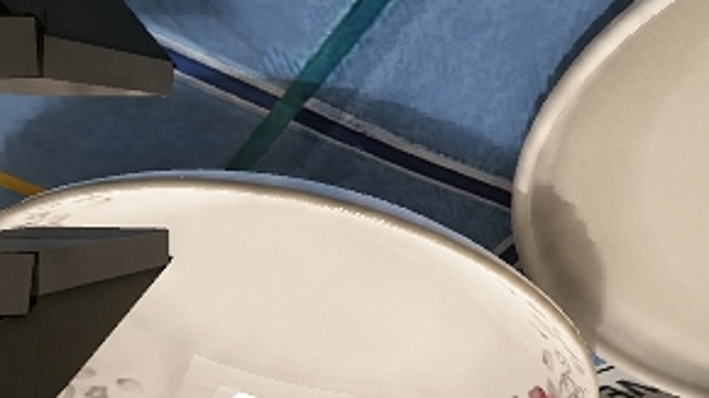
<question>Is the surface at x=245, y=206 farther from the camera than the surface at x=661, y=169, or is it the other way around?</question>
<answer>the surface at x=245, y=206</answer>
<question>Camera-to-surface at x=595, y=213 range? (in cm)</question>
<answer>22.5 cm</answer>
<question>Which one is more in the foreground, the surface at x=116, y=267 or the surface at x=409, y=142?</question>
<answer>the surface at x=116, y=267</answer>
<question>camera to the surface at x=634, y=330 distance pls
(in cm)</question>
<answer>26.6 cm</answer>
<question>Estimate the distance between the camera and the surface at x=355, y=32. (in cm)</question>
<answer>18.9 cm</answer>
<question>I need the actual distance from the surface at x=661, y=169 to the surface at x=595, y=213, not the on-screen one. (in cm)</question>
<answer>2.4 cm</answer>
